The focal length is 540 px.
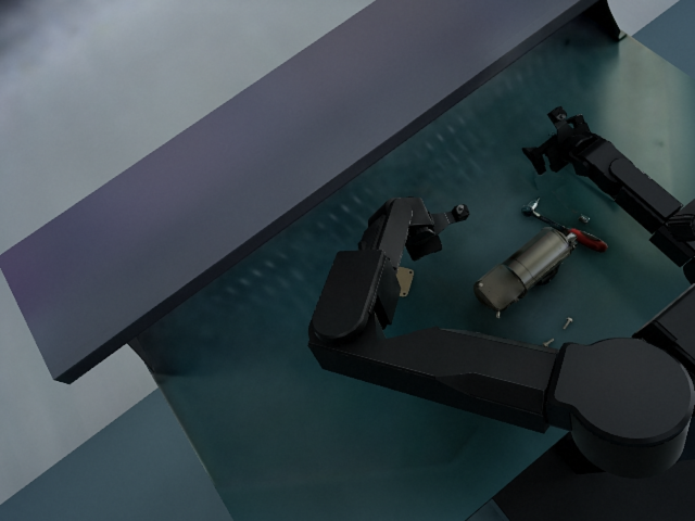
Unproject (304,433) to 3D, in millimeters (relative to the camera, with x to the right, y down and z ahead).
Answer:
(-92, 370, 1144)

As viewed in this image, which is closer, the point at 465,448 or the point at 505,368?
the point at 505,368

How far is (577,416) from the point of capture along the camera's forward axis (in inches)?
21.93

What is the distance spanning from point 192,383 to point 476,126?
94.2 centimetres

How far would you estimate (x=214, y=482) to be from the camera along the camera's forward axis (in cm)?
113.1

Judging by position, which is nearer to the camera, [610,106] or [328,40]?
[328,40]

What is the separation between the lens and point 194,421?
1.19m

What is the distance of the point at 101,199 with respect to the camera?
3.098 feet

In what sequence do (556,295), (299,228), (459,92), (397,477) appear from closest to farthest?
(459,92) → (397,477) → (556,295) → (299,228)

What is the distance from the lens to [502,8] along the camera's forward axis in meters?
0.98

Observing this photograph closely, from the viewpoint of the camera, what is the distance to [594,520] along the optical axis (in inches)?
58.19

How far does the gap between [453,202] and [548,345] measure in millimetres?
401

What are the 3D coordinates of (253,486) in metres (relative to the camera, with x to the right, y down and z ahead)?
(-0.196, 0.472, 1.117)

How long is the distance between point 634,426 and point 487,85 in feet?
3.61

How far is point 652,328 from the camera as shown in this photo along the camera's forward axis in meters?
0.58

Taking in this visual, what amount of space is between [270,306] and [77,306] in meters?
0.48

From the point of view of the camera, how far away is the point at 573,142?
1.13 m
